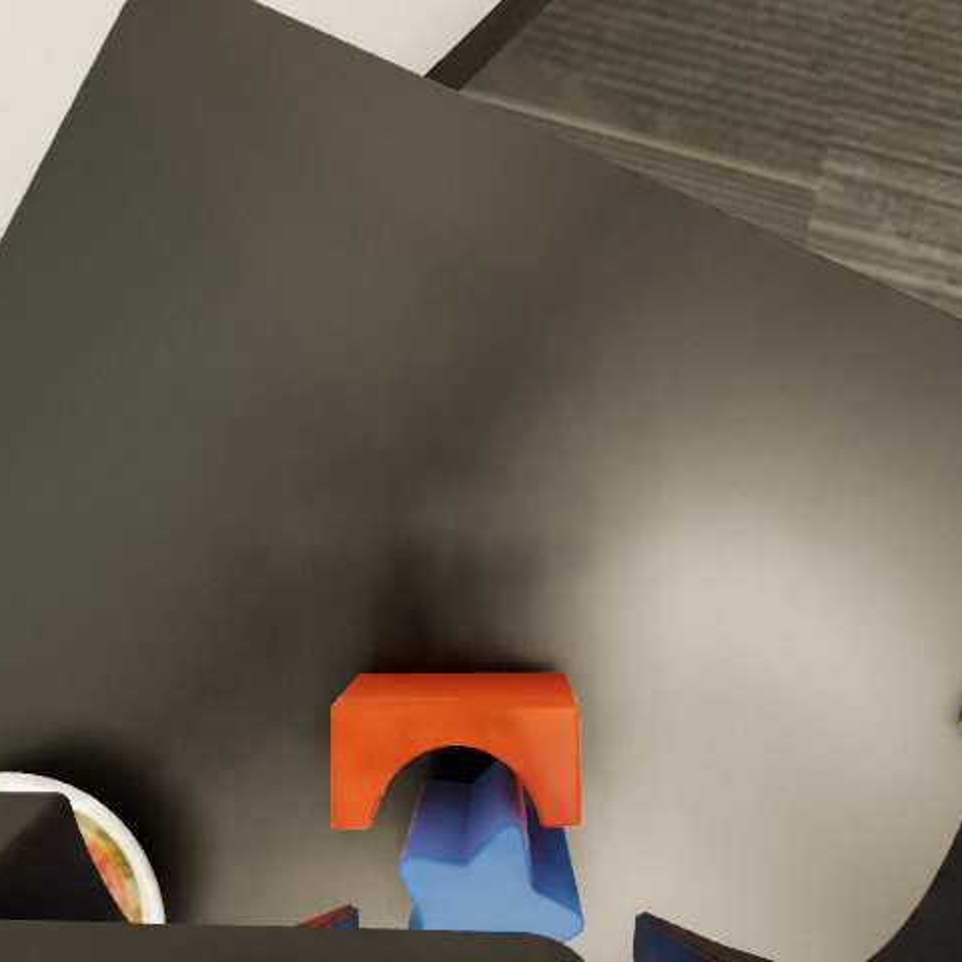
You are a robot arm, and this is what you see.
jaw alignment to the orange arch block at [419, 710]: left: 19 mm; up: 40 mm
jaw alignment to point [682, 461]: right: 54 mm; up: 91 mm
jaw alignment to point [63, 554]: left: 127 mm; up: 65 mm
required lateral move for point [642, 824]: right
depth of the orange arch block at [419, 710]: 146 mm
